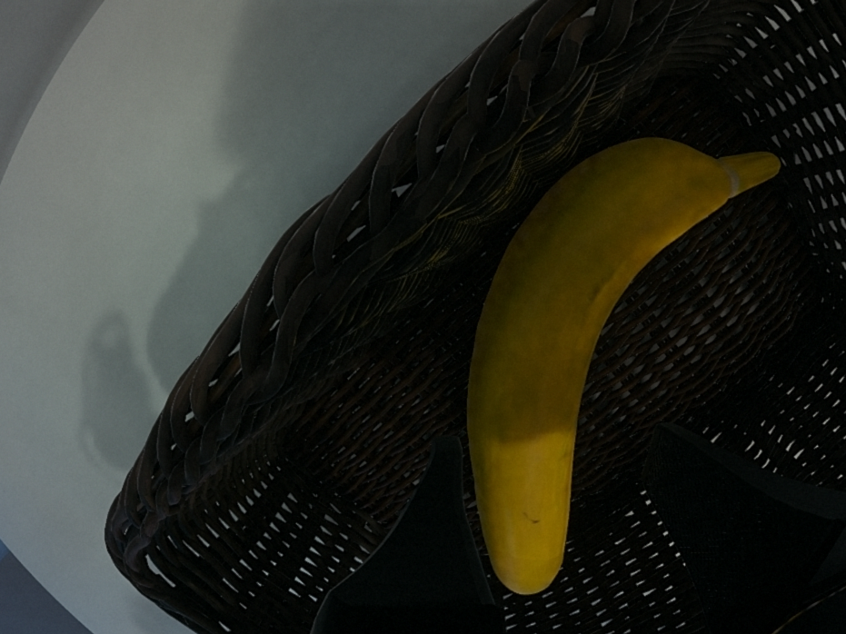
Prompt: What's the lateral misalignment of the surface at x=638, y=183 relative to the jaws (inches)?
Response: Right: 0.8 in.

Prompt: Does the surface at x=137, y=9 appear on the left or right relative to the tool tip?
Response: Left.

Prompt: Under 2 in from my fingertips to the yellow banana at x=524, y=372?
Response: Yes.

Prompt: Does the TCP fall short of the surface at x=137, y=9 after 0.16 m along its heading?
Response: No.

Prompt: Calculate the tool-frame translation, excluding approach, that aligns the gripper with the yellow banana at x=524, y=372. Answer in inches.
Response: Left: 0.4 in, up: 0.9 in.

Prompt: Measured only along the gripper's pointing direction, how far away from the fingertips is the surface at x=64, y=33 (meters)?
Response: 0.095 m.

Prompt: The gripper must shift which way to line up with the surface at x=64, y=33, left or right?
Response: Left.

